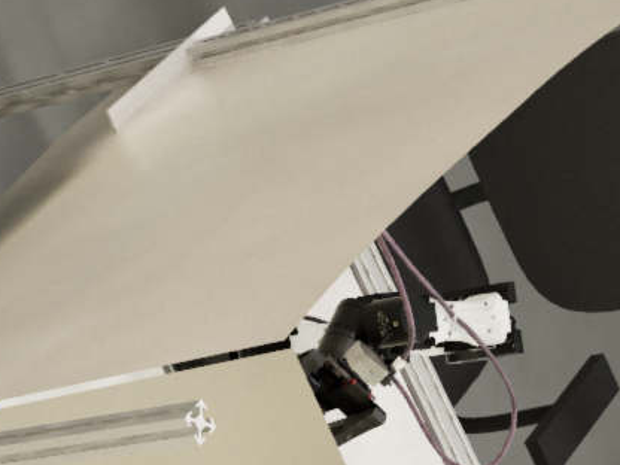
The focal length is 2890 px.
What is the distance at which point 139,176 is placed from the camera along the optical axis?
135.74 inches

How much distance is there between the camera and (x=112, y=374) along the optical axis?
269.8 cm

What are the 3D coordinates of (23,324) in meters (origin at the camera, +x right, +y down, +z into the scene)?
(-0.304, 0.097, 3.048)

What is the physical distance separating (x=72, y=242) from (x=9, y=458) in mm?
656

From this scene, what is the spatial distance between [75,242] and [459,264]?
1.60 meters

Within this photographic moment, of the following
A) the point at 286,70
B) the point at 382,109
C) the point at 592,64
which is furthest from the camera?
the point at 592,64

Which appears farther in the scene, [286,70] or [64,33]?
[64,33]

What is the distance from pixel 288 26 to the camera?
12.340ft

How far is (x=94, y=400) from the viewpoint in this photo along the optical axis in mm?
2724

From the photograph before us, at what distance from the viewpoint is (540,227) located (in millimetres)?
4738

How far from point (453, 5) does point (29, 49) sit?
133.1 centimetres

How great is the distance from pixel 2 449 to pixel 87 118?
1.27 m

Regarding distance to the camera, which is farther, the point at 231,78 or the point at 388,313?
the point at 231,78

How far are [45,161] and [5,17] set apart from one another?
1.00 metres

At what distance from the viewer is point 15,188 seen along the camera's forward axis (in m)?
3.75

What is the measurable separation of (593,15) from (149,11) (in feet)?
6.28

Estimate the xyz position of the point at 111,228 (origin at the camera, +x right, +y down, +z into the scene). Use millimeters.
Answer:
(-225, -4, 3266)

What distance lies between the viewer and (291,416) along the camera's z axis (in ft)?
8.57

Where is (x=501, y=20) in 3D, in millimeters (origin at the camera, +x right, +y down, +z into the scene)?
(226, -250, 3414)

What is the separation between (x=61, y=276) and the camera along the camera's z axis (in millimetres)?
3168

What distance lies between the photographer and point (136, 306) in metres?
2.87

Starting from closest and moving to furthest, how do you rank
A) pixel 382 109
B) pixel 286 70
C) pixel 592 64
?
pixel 382 109
pixel 286 70
pixel 592 64

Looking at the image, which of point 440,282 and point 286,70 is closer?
point 286,70
